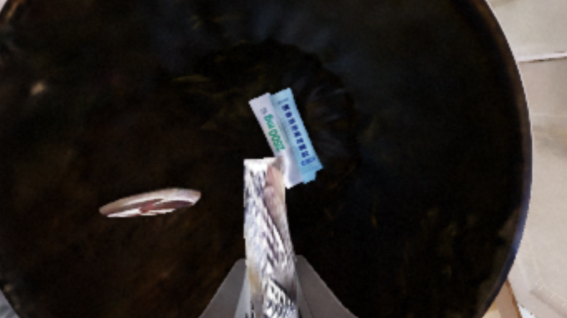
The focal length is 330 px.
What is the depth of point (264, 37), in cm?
30.4
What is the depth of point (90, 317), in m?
0.198
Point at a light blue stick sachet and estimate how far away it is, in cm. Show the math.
Position in the image: (300, 136)
Edge pixels: (279, 92), (314, 178)
Size in pixels = √((314 − 279)² + (178 − 92)²) = 93 px
True size ≈ 9.8 cm
Depth = focal length × true size ÷ size in pixels = 330 × 9.8 ÷ 93 = 34.8 cm
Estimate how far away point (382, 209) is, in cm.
28.9
